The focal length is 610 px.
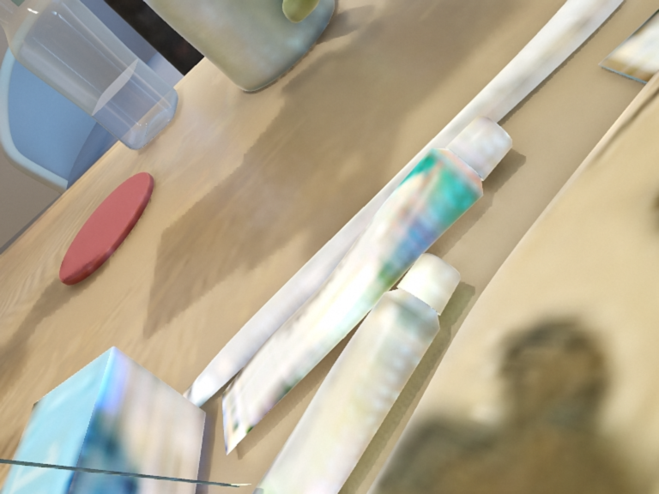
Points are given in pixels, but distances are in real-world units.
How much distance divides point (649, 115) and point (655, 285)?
0.153 feet

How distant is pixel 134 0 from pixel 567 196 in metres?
0.622

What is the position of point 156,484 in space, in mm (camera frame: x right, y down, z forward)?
(-47, 65, 166)

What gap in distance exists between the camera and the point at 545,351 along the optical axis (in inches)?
4.42

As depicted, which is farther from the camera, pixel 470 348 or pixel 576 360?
pixel 470 348

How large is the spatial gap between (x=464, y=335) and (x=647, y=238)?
0.144ft

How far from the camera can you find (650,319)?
3.74 inches

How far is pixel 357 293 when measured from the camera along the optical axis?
0.168 metres

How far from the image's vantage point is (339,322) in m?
0.168

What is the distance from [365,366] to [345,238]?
0.197 feet

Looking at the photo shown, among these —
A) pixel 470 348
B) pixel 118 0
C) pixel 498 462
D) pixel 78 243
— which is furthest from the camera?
pixel 118 0

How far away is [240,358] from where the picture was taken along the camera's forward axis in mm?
198

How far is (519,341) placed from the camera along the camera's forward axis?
0.392 feet

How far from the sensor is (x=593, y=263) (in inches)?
4.55

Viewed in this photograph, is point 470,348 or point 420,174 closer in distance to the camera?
point 470,348

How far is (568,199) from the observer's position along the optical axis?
137 millimetres

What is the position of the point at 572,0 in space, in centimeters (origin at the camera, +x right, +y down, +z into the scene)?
(7.7, -7.8, 19.1)
